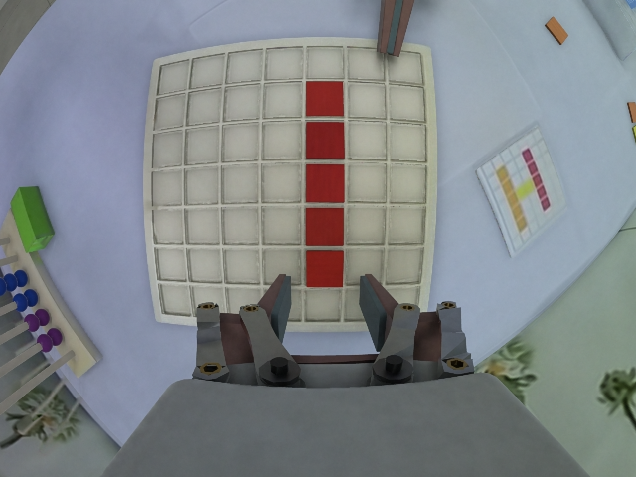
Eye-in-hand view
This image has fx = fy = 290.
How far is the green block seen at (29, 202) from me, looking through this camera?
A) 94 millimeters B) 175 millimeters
B) 175 millimeters
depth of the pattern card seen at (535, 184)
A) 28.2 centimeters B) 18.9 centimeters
B) 18.9 centimeters
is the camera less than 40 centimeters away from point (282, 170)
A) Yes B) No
A) Yes
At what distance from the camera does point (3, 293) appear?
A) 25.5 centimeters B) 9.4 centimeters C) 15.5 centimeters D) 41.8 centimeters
C) 15.5 centimeters
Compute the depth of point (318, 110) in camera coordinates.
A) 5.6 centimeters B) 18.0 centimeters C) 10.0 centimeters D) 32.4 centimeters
B) 18.0 centimeters
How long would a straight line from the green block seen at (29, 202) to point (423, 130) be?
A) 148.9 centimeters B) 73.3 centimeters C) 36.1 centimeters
C) 36.1 centimeters
